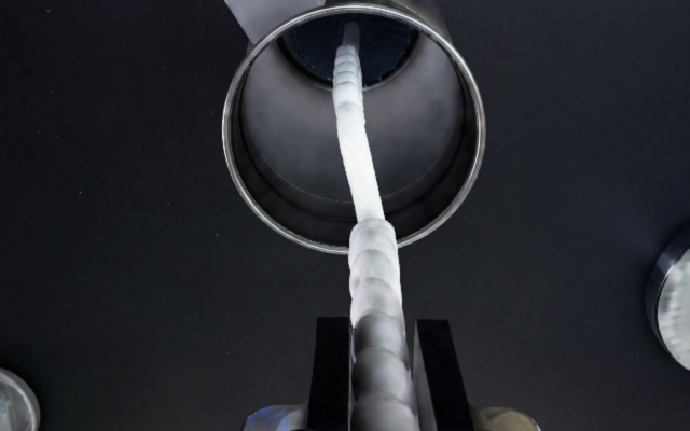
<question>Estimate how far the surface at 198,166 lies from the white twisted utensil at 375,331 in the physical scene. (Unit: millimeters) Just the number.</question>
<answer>349</answer>
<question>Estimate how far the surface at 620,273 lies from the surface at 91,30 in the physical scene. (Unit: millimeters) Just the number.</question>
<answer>385</answer>
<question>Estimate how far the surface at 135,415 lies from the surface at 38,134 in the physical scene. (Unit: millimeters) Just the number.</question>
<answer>229</answer>
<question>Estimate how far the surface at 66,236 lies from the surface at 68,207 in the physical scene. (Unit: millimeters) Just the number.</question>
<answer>22</answer>
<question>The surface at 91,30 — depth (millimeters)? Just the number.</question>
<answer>443</answer>
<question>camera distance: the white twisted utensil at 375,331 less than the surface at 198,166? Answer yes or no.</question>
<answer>Yes</answer>
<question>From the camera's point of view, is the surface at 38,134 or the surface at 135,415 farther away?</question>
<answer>surface at 135,415</answer>
